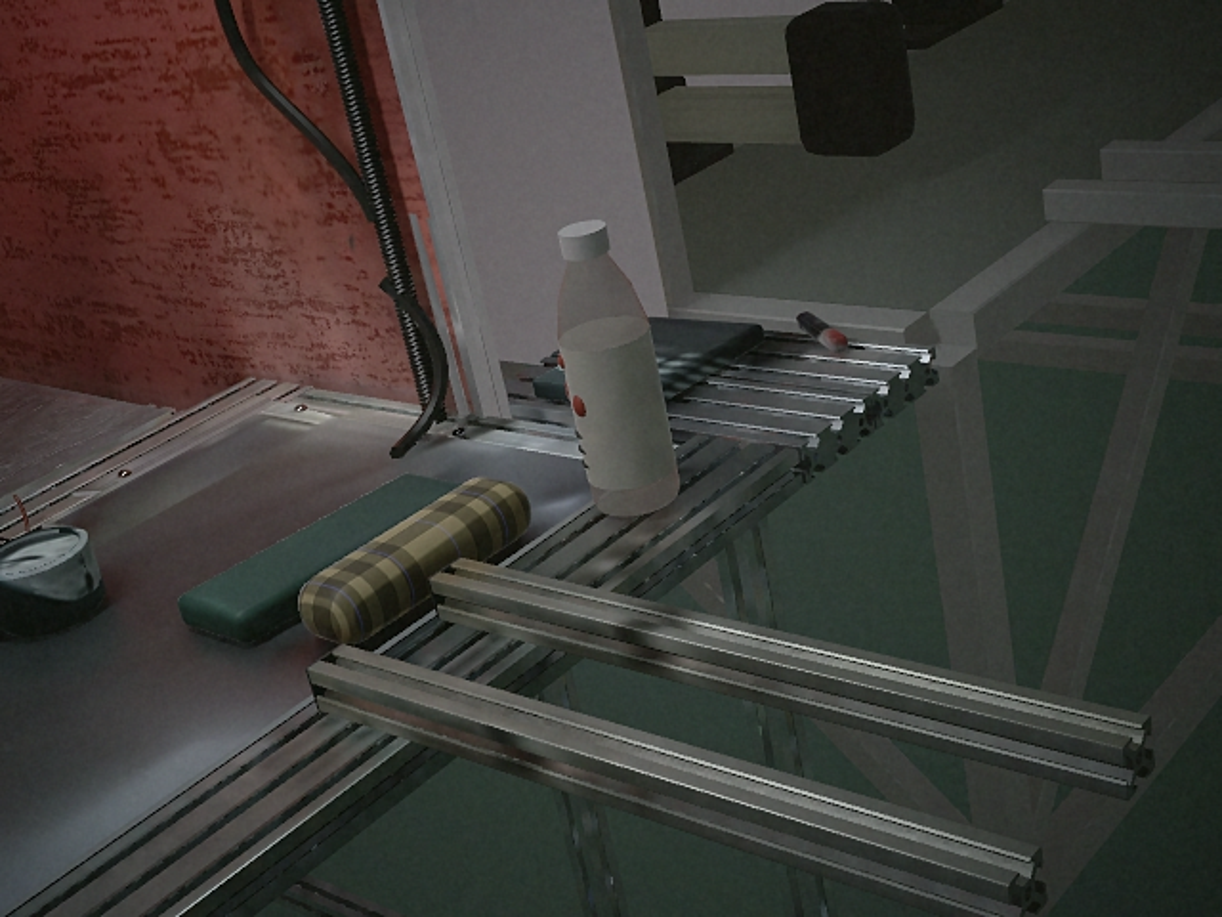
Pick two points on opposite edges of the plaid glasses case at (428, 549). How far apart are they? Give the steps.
Real size: about 17.1 cm
Edges: (307, 629), (521, 488)
Apparent size = sqrt((521 - 307)^2 + (629 - 488)^2) = 256 px
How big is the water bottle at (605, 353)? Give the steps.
Real size: about 19.8 cm
Edges: (579, 222), (638, 515)
Apparent size = sqrt((638 - 579)^2 + (515 - 222)^2) = 299 px
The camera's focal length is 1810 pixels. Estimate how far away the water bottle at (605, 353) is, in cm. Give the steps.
Depth = focal length * real size / apparent size = 1810 * 19.8 / 299 = 119.9 cm
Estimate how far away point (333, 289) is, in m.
1.481
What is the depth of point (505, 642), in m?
1.089
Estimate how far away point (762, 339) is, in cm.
144.7
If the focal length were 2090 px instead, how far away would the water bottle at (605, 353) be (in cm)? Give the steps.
Depth = focal length * real size / apparent size = 2090 * 19.8 / 299 = 138.4 cm
